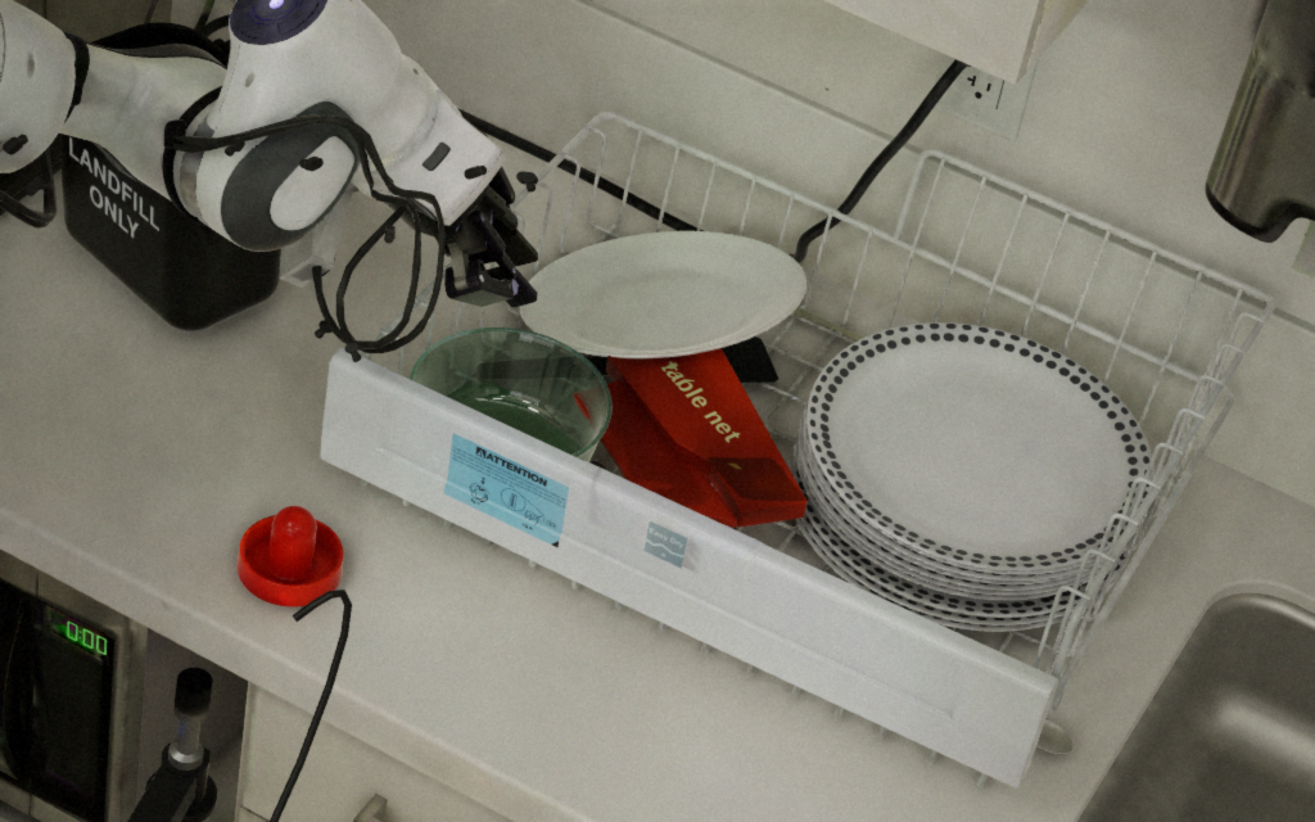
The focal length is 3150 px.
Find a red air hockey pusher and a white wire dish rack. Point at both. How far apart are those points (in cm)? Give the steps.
Red air hockey pusher: at (292, 559), depth ≈ 221.0 cm
White wire dish rack: at (713, 565), depth ≈ 215.1 cm
Difference in the image plane ≈ 29.5 cm
Depth difference = 221.0 - 215.1 = 5.9 cm
Straight-line distance = √(difference in the image plane² + depth difference²) = √(29.5² + 5.9²) = 30.1 cm
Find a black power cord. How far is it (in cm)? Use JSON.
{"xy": [921, 113], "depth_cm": 234.9}
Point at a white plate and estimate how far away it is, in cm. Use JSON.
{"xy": [904, 410], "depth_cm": 237.9}
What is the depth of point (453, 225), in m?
2.19
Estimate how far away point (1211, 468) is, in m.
2.48
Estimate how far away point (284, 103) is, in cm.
203.1
